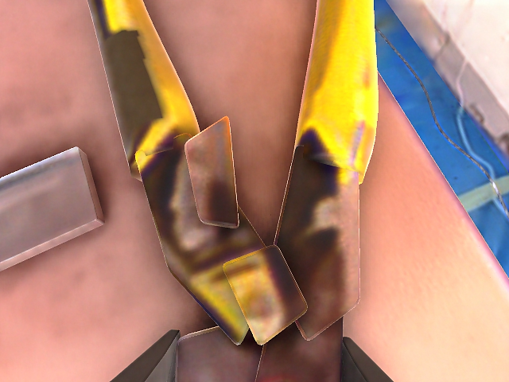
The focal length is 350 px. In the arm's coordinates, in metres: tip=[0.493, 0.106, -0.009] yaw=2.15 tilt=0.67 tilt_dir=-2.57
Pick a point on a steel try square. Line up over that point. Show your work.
Steel try square: pixel (40, 208)
Where the gripper would land: (257, 348)
Error right in the picture ≈ -0.081 m
Error up in the picture ≈ 0.041 m
Picture right, in the arm's axes = (cos(yaw), sin(yaw)) = (cos(2.15), sin(2.15)) = (-0.547, 0.837)
Picture up, in the arm's axes = (-sin(yaw), cos(yaw)) = (-0.837, -0.547)
Move = error right · picture right + error up · picture up = -0.081 · (-0.547, 0.837) + 0.041 · (-0.837, -0.547) = (0.010, -0.090) m
Target = tip + move = (0.493, 0.106) + (0.010, -0.090) = (0.503, 0.016) m
Distance to move = √(0.010² + (-0.090)²) = 0.091 m
Lined up before the move (within 0.02 m)? 0.091 ≥ 0.02, so no
